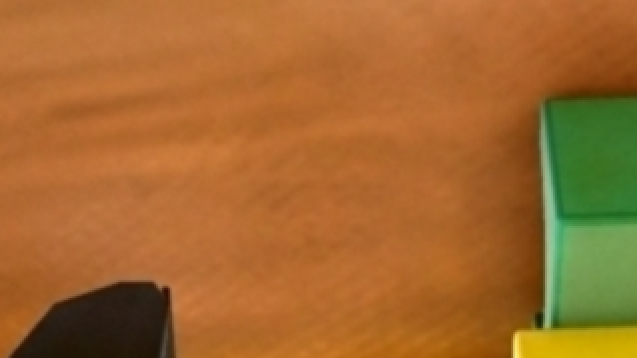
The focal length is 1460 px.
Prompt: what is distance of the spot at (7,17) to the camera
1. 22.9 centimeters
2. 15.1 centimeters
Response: 1

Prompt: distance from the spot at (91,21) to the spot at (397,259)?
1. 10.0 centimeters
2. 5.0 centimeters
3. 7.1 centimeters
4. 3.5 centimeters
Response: 3

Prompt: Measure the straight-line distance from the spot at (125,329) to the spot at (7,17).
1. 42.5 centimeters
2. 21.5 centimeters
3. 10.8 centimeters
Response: 3

